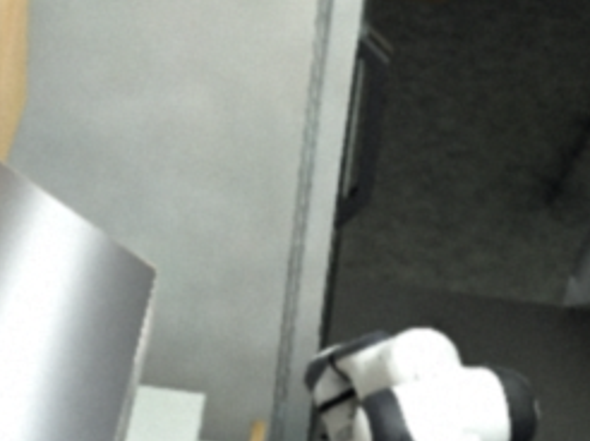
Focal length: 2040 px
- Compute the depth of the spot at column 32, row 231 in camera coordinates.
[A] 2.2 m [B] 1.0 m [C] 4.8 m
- A
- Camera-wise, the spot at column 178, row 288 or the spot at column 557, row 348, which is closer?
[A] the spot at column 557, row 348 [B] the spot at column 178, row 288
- B
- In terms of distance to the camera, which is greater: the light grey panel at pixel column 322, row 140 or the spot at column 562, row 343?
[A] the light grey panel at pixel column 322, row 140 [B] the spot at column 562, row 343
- B
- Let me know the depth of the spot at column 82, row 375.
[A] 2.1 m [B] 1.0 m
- A
